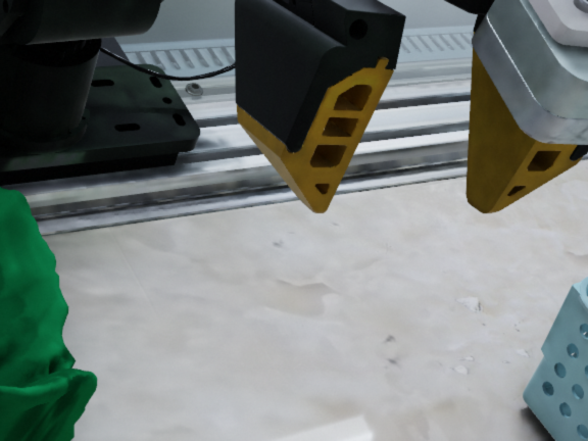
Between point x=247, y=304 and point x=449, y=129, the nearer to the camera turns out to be point x=247, y=304.
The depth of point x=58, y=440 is 0.520m.
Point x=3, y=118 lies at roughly 0.655m from the camera.
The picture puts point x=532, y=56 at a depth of 0.302m.
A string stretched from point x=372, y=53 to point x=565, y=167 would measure 0.105m.
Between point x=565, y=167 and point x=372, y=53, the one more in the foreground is point x=372, y=53.
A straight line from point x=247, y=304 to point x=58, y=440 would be 0.169m long.
